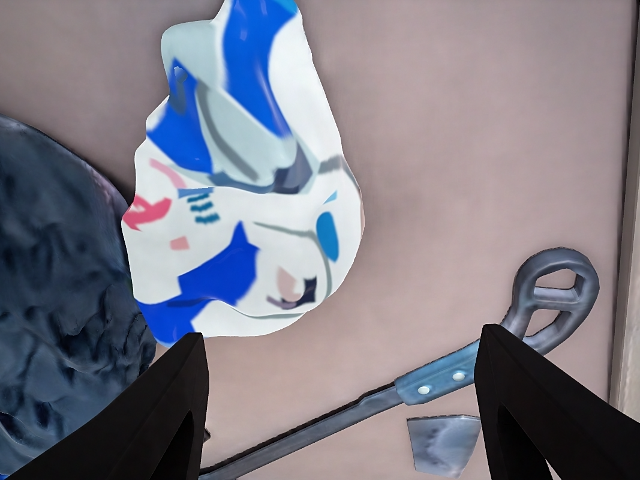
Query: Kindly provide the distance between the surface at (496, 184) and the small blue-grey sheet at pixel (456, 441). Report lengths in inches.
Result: 6.9 inches
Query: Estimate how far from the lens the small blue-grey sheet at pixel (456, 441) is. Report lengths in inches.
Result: 13.3 inches
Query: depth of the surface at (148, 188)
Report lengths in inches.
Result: 7.3 inches
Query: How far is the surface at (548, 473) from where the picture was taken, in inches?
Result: 3.7 inches
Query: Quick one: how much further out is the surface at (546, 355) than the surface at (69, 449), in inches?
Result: 8.9 inches
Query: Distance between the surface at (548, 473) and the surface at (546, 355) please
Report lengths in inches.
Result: 8.5 inches
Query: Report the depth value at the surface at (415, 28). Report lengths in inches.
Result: 7.8 inches
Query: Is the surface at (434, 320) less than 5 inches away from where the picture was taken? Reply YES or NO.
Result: NO
